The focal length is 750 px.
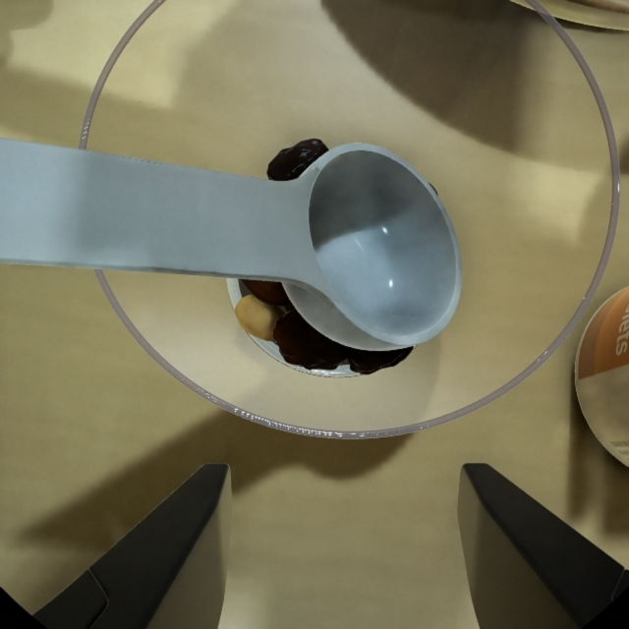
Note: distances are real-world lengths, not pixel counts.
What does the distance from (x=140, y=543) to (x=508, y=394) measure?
114mm

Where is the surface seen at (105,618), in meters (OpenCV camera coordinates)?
(-0.022, 0.032, 0.078)

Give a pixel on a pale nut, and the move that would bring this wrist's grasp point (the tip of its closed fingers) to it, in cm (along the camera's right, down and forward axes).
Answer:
[264,319], offset (-1.7, -2.8, 5.4)

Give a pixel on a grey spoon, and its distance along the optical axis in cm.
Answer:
[336,230], 17.2 cm

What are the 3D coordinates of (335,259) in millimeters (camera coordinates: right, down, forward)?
(5, -12, 169)

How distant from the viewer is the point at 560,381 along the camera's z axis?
184mm

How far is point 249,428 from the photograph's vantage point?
0.596 feet

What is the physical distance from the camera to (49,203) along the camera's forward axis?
0.367 ft

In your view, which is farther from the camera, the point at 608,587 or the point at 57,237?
the point at 57,237

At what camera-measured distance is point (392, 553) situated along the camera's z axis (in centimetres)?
17.6

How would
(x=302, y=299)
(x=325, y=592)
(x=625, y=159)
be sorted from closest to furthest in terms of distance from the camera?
(x=302, y=299) → (x=325, y=592) → (x=625, y=159)

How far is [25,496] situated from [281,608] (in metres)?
0.066

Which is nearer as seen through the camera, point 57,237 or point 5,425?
point 57,237

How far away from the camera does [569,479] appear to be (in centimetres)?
17.9

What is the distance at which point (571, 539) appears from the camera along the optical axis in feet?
0.311

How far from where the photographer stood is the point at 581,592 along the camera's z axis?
8.3 centimetres

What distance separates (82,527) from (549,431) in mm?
114

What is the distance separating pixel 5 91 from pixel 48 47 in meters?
0.017

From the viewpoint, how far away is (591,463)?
0.591 ft
